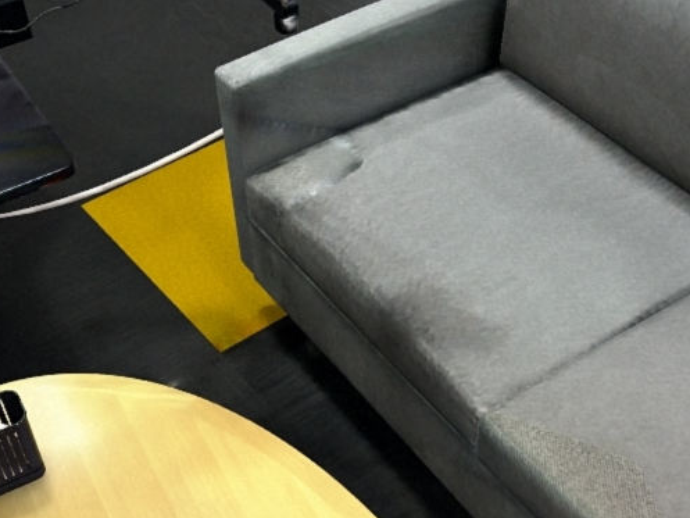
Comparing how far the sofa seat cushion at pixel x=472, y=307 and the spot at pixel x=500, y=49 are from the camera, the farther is the spot at pixel x=500, y=49.
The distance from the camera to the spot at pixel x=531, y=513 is 158 cm.
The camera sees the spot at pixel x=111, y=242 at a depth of 254 cm.
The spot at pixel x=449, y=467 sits 176 cm from the camera.
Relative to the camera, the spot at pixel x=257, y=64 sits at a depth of 194 cm.
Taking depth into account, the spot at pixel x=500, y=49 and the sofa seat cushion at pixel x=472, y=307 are 72 cm apart.
